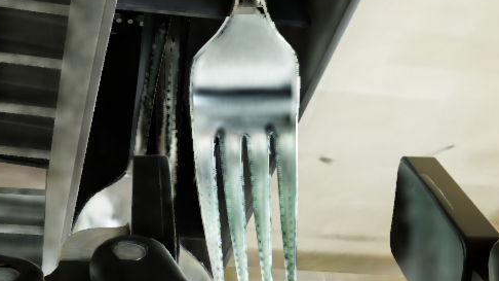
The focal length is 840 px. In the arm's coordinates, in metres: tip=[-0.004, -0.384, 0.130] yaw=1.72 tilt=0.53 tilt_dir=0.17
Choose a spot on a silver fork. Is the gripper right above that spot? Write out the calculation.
Silver fork: at (242, 88)
Where the gripper would land: (258, 44)
Offset right in the image ≈ -0.003 m
Offset up in the image ≈ -0.010 m
Image right, in the arm's axes = (cos(yaw), sin(yaw)) = (cos(1.72), sin(1.72)) = (-0.149, 0.989)
Image up, in the arm's axes = (-sin(yaw), cos(yaw)) = (-0.989, -0.149)
Move = offset right × image right + offset up × image up = -0.003 × (-0.149, 0.989) + (-0.010) × (-0.989, -0.149) = (0.010, -0.001) m
Target = tip + move = (-0.004, -0.384) + (0.010, -0.001) = (0.006, -0.385) m
Distance to move = √(0.010² + (-0.001)²) = 0.010 m
Lined up (within 0.02 m)? 0.010 < 0.02, so yes
